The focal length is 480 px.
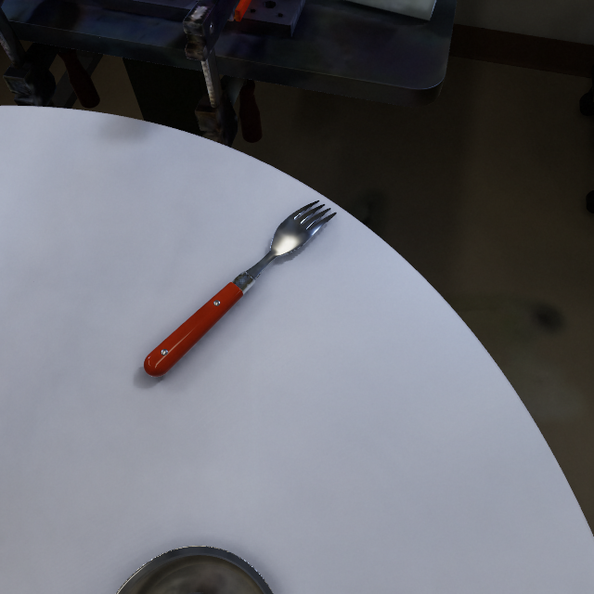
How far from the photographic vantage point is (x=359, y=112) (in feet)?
4.827

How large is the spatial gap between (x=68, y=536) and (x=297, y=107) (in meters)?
1.402

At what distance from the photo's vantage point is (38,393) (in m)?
0.326

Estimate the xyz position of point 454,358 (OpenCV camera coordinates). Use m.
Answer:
(0.112, 0.044, 0.341)

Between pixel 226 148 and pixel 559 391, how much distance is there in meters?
0.997

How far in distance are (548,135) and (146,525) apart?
156.2 centimetres

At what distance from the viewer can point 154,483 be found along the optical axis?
301mm

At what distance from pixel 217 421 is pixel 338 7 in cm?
39.0

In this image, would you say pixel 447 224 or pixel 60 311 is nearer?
pixel 60 311

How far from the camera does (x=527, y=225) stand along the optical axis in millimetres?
1295

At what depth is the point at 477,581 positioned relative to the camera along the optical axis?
28.0 cm

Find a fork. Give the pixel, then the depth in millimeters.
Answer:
(210, 313), 341 millimeters

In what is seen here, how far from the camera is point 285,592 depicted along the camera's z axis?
0.906ft

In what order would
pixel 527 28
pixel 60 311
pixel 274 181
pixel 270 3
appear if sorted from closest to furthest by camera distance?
pixel 60 311, pixel 274 181, pixel 270 3, pixel 527 28

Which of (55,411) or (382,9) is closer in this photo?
(55,411)

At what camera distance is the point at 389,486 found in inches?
11.91

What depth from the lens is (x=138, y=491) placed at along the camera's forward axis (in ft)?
0.982

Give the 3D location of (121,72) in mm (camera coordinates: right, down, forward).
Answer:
(-562, -716, 1530)
